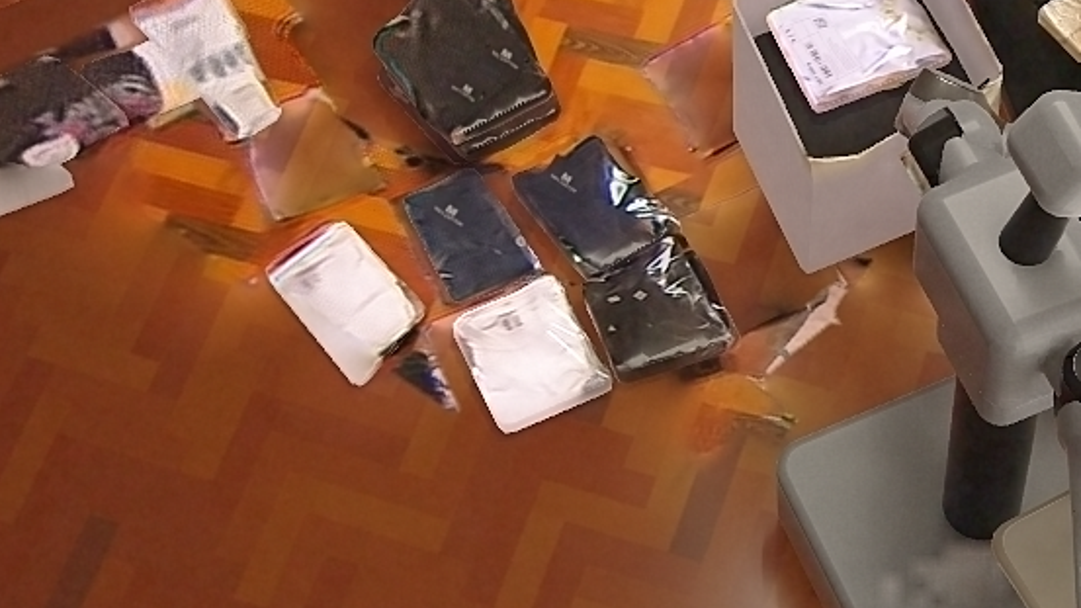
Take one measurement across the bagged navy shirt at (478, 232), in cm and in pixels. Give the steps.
True span ≈ 17.5 cm
Edge pixels: (430, 257), (509, 218)
Apparent span = √((509 - 430)² + (257 - 218)²) = 88 px
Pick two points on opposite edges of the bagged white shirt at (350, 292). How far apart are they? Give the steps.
True span ≈ 19.8 cm
Edge pixels: (309, 330), (383, 264)
Apparent span = √((383 - 309)² + (330 - 264)²) = 99 px
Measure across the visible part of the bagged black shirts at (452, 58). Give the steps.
True span ≈ 27.6 cm
Edge pixels: (400, 85), (523, 23)
Apparent span = √((523 - 400)² + (85 - 23)²) = 138 px
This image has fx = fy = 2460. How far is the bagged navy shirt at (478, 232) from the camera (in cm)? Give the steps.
Depth = focal length × true span / apparent span = 2460 × 17.5 / 88 = 489.2 cm
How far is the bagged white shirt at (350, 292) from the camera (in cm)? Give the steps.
Depth = focal length × true span / apparent span = 2460 × 19.8 / 99 = 492.0 cm
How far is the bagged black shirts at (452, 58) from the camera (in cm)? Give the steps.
Depth = focal length × true span / apparent span = 2460 × 27.6 / 138 = 492.0 cm
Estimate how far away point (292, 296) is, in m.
4.77
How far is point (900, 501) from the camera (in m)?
4.16
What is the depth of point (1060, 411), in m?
3.27
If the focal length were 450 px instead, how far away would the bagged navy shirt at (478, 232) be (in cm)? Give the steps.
Depth = focal length × true span / apparent span = 450 × 17.5 / 88 = 89.5 cm
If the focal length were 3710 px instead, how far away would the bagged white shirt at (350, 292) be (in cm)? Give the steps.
Depth = focal length × true span / apparent span = 3710 × 19.8 / 99 = 742.0 cm
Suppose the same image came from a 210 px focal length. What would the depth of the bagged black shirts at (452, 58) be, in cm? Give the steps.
Depth = focal length × true span / apparent span = 210 × 27.6 / 138 = 42.0 cm
